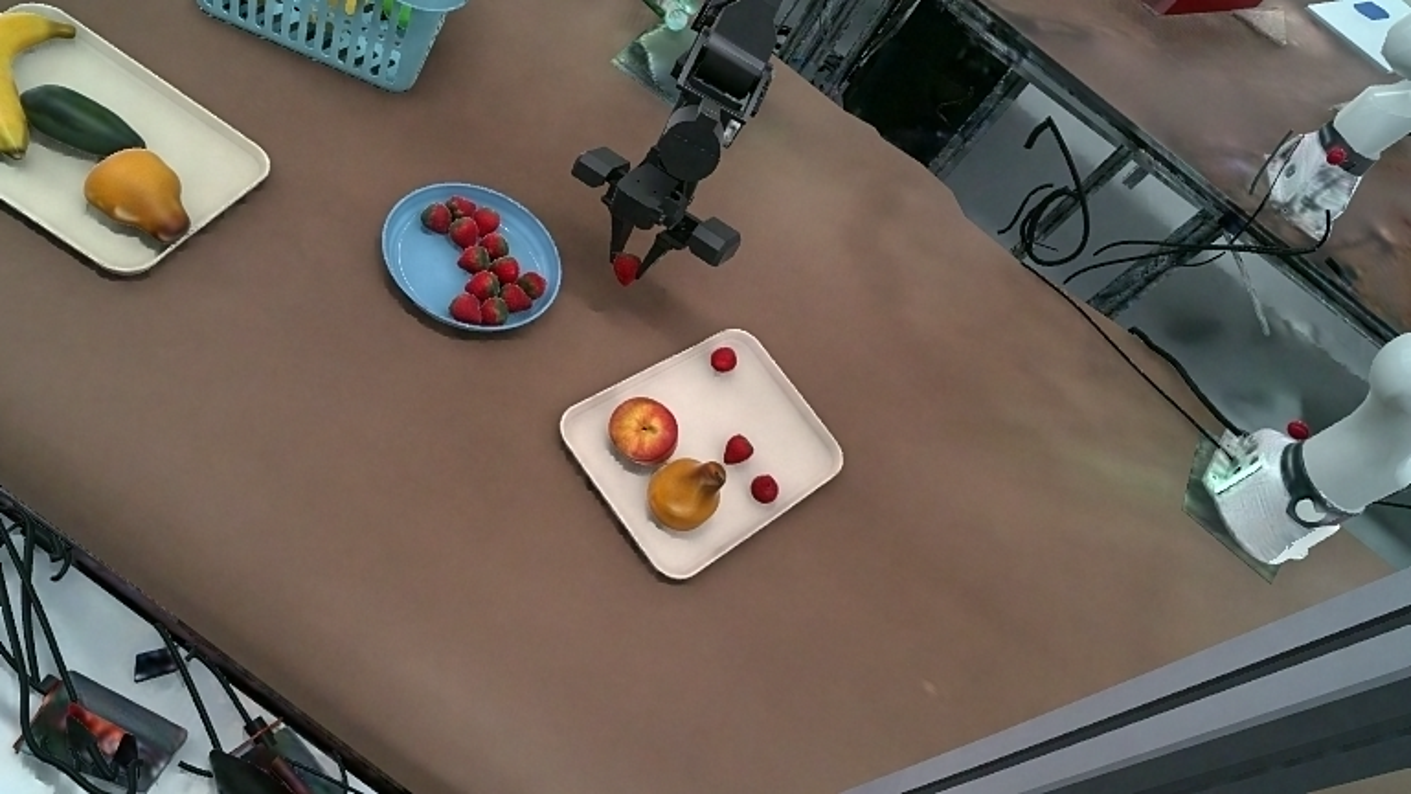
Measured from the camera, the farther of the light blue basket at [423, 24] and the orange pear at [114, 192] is the light blue basket.
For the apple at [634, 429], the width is 2.9 inches.
